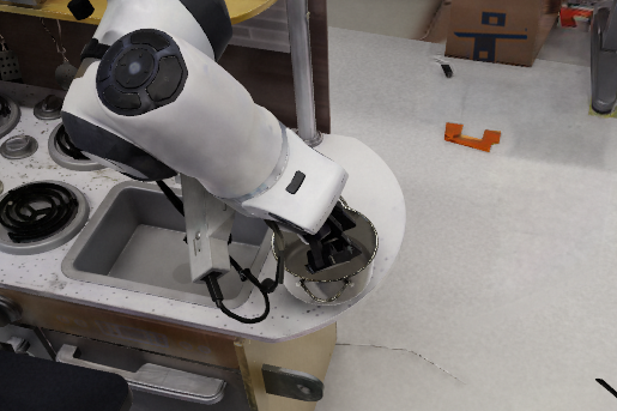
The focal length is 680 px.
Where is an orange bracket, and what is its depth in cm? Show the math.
Position in the image: (465, 140)
Edges: (444, 133), (499, 142)
Apparent span = sqrt((499 - 444)^2 + (142 - 133)^2) = 56 px
True span: about 15.6 cm
Depth = focal length * true span / apparent span = 680 * 15.6 / 56 = 189.4 cm
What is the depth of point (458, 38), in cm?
212.1
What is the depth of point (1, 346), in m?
0.678
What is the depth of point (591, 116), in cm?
200.3
